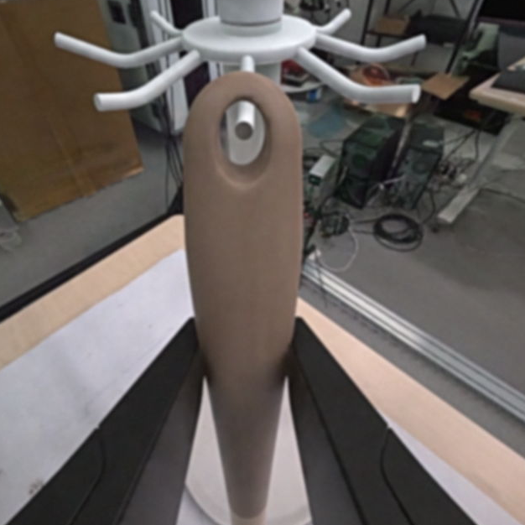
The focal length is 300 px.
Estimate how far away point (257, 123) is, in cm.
10.2
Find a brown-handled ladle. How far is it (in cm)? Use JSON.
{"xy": [231, 220], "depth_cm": 5.3}
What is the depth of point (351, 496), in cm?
4.0
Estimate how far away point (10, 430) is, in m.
0.385
